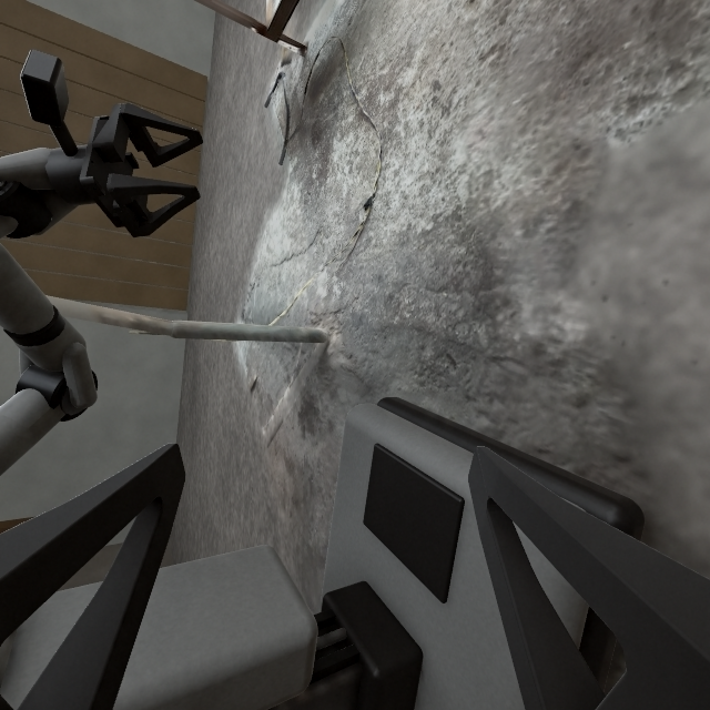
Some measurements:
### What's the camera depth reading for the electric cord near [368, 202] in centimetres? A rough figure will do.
104

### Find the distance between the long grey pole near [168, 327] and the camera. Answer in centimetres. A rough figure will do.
97

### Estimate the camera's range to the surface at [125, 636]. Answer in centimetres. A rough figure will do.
9

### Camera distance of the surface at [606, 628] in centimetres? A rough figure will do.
44

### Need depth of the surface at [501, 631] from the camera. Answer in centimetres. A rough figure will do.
43

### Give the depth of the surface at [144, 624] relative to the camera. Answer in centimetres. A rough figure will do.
39

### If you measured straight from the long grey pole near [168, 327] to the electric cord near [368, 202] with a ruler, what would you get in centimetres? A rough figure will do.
63

